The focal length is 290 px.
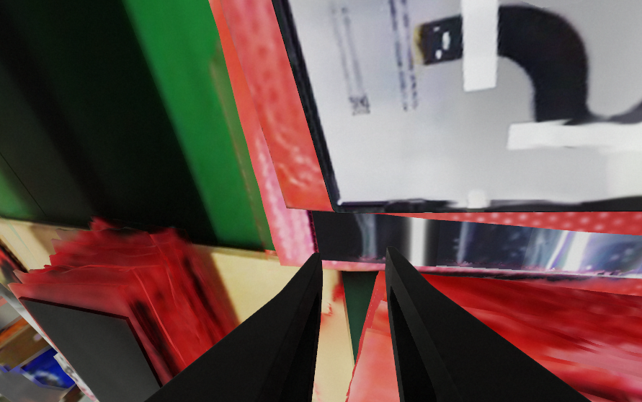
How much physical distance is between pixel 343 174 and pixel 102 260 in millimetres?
345

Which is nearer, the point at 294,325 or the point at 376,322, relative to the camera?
the point at 294,325

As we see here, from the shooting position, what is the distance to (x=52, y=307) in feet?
1.05

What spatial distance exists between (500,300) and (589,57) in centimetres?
19.0

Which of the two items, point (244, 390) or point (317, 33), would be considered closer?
point (244, 390)

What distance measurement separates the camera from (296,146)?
15.7cm

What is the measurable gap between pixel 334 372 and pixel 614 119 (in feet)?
1.59

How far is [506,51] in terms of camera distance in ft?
0.31

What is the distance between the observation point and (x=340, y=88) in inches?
4.88

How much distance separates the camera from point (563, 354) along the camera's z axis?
18.8 centimetres

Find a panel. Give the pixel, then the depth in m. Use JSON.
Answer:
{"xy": [117, 369], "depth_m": 0.368}

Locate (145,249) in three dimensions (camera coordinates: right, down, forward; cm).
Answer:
(-19.3, 5.3, 33.4)

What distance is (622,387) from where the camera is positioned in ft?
0.55

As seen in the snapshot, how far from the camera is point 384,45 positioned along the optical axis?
108mm

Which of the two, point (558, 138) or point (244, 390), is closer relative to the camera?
point (244, 390)

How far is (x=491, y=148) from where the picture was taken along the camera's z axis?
0.378 feet

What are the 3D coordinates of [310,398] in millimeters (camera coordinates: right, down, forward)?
(-3, 62, 91)
